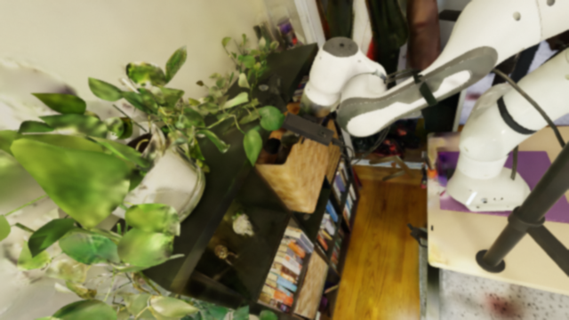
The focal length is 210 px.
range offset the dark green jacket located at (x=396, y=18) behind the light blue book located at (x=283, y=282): 14.0 inches
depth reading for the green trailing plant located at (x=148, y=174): 19.1 inches
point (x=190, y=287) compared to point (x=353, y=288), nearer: point (x=190, y=287)
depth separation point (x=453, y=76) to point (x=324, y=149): 24.5 inches
